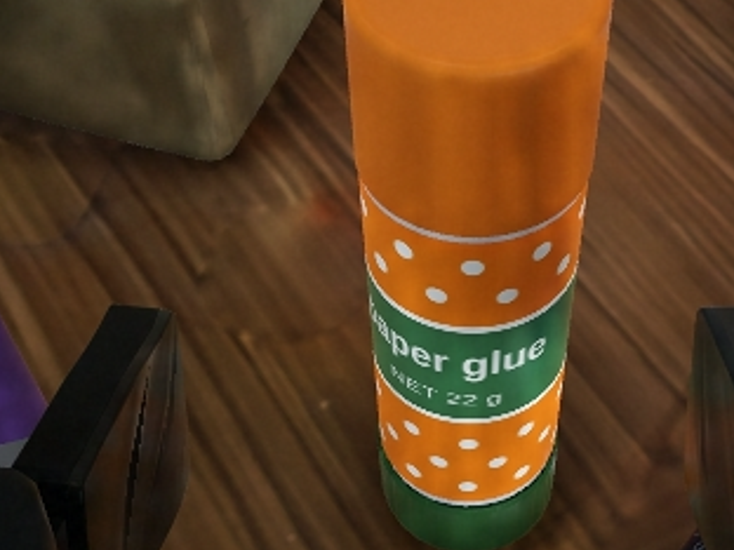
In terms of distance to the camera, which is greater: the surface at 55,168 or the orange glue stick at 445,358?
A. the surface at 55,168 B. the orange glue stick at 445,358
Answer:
A.
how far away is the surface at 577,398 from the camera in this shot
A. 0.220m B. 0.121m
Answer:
A.
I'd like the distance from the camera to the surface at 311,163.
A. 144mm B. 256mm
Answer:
B.
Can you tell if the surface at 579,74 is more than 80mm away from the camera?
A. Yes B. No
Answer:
A.
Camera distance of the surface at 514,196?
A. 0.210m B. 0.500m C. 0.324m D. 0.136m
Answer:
D.
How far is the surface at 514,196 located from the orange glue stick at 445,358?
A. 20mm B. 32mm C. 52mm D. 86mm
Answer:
B.
